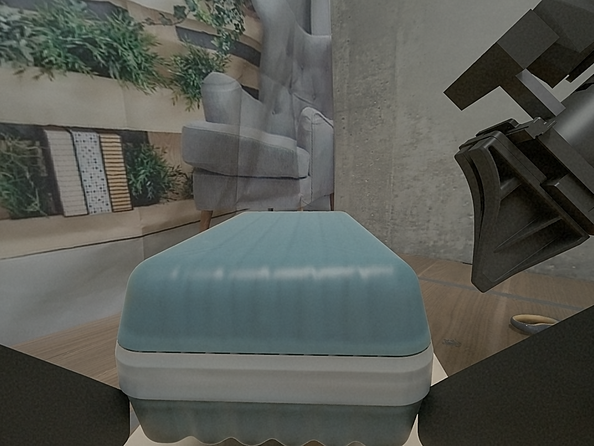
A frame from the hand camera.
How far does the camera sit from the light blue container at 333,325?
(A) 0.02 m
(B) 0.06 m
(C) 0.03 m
B
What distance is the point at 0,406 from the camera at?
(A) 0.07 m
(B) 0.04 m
B
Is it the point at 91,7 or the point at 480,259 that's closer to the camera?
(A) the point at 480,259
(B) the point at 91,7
A
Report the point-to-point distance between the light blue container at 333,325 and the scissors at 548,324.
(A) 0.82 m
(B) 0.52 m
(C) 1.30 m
B
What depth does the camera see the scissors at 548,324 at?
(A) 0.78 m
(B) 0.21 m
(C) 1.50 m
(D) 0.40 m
D
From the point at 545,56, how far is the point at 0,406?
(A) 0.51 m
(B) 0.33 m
B
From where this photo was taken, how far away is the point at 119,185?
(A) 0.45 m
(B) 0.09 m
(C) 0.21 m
A
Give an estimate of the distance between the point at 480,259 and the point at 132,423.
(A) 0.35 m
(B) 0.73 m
A
